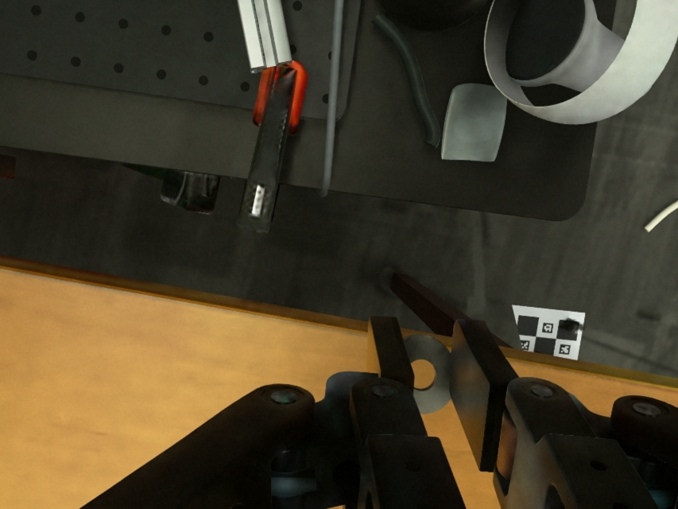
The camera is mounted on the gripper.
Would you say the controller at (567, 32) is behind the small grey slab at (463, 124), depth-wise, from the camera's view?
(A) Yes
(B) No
B
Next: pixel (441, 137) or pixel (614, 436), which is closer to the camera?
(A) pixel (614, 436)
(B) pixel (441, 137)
A
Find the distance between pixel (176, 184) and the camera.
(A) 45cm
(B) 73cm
A
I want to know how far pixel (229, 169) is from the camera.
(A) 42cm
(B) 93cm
A
